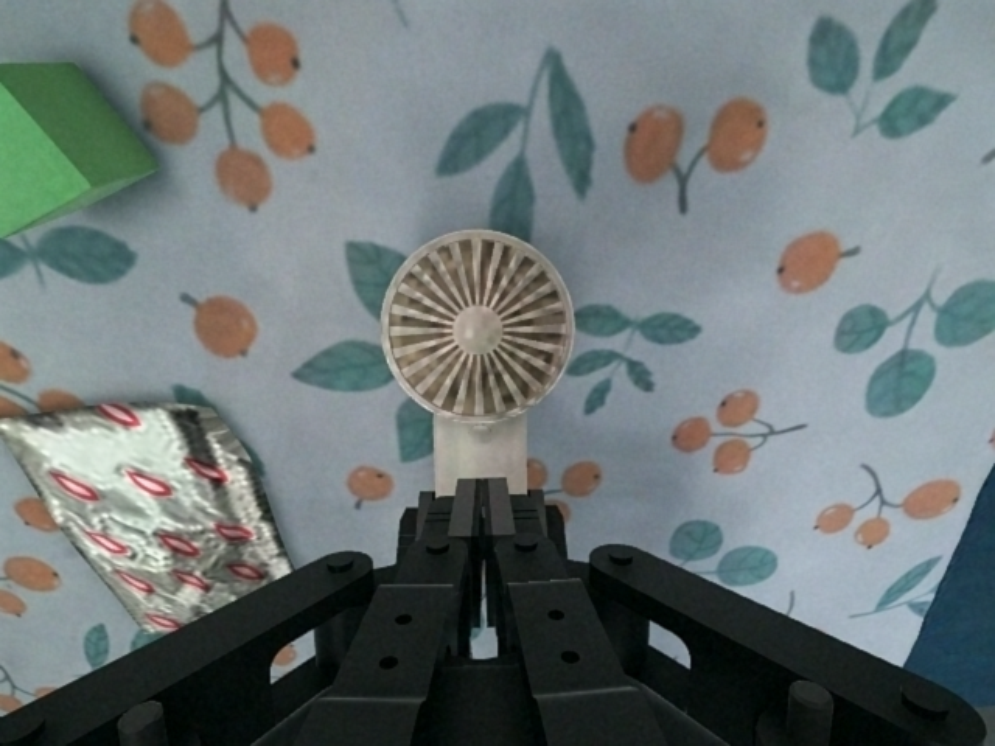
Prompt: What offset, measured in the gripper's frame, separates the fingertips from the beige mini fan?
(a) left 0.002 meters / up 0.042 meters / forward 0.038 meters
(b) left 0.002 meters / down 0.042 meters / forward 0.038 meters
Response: a

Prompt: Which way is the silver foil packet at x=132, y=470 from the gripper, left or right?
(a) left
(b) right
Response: a

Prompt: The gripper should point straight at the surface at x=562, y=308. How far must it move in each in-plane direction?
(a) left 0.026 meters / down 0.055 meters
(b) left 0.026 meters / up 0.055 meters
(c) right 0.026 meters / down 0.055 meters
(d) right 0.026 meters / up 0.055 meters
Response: d

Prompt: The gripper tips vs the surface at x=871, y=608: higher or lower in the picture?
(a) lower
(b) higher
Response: b

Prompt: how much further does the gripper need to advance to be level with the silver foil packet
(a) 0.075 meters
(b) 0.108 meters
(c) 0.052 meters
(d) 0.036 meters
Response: b

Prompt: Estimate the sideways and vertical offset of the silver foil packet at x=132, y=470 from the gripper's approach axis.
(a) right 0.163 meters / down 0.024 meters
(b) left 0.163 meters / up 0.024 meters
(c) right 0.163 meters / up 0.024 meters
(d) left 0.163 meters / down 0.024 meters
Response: d

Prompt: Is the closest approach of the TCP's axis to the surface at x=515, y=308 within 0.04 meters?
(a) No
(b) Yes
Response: a

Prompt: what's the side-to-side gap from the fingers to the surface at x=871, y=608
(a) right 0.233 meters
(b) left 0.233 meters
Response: a

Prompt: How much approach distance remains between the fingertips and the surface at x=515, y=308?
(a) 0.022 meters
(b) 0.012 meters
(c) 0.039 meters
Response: c

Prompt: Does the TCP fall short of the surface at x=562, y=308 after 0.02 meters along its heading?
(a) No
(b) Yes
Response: b

